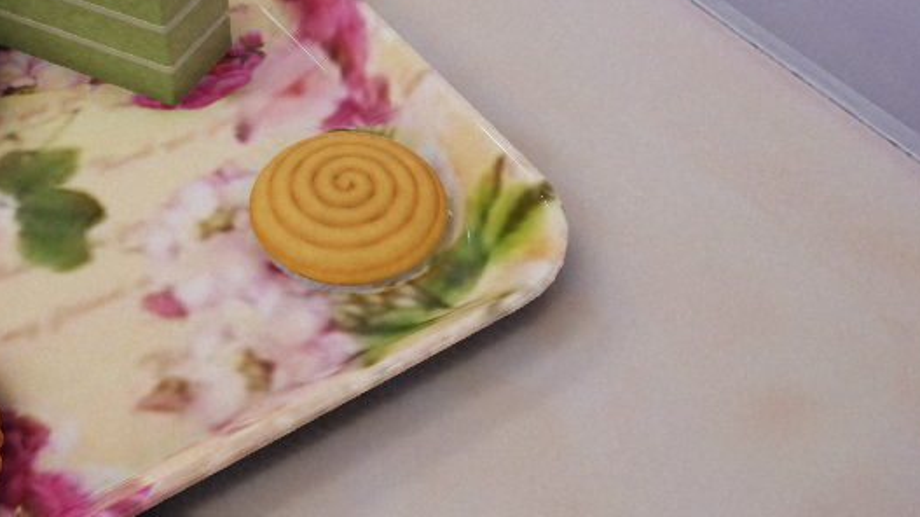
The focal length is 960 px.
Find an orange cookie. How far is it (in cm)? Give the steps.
Position in the image: (365, 198)
Endpoints: (250, 208), (448, 208)
Span in the image = 448 - 250 = 198 px
Actual span ≈ 4.2 cm
Distance = focal length × actual span / span in the image = 960 × 4.2 / 198 = 20.4 cm
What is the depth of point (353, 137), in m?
0.212
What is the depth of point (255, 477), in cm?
16.9
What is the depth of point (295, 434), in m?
0.175
